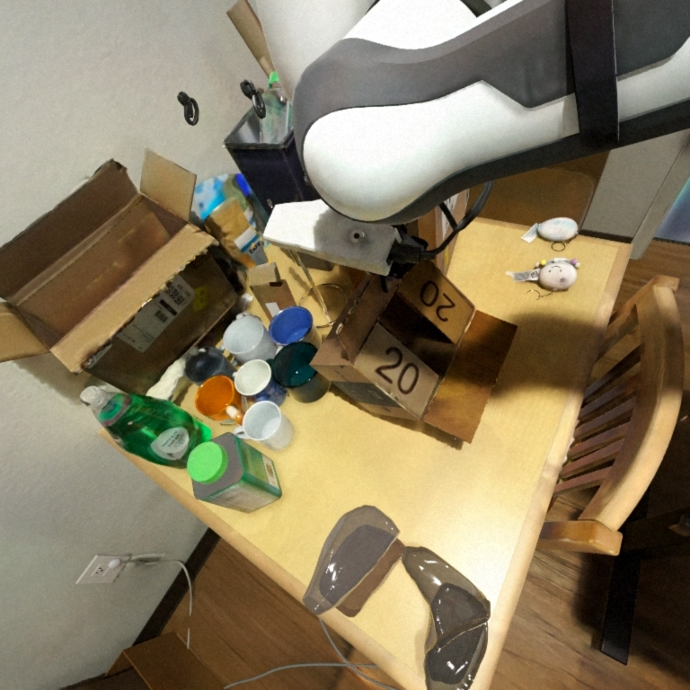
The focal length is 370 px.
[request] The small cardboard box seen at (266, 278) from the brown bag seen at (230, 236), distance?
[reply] Around 0.162 m.
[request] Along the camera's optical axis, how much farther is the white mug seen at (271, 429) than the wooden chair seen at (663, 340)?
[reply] Around 0.189 m.
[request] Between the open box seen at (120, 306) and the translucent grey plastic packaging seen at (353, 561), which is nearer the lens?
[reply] The translucent grey plastic packaging.
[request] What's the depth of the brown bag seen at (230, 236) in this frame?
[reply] Around 0.883 m.
